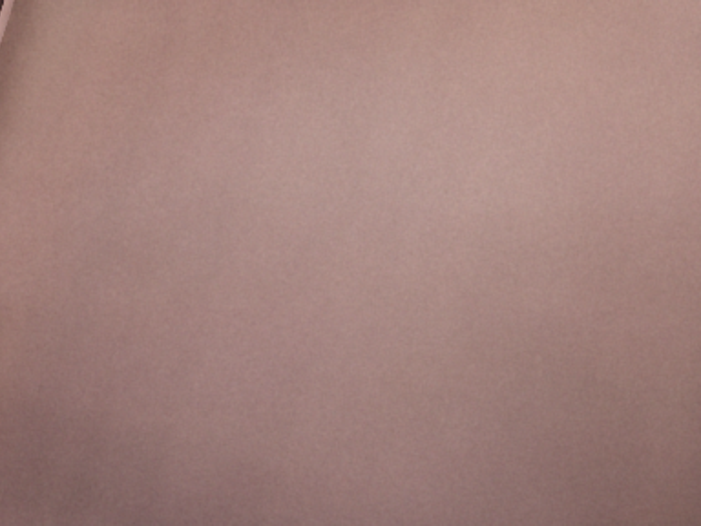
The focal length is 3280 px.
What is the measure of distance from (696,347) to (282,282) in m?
0.083

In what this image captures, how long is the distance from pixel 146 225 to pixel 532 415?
0.085 meters

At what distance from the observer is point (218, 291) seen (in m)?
0.646

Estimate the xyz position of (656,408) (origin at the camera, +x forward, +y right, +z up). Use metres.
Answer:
(0.642, 0.060, -0.028)

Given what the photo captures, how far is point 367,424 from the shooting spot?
64.0 centimetres

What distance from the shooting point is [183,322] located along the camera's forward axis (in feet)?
2.114

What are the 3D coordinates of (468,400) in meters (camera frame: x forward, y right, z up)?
(0.642, 0.023, -0.027)

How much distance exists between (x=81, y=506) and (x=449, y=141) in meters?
0.103

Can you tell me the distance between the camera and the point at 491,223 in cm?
65.0

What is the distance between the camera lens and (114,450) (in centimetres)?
63.8

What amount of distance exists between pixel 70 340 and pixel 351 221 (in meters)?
0.060

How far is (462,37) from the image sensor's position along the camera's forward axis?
660 mm

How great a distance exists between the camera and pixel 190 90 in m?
0.656

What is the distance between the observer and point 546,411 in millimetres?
642

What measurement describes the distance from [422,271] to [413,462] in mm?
38

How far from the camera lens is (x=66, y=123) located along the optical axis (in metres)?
0.653

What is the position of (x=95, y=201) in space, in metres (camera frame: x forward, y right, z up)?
(0.650, -0.050, 0.012)

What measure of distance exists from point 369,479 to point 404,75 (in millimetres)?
82
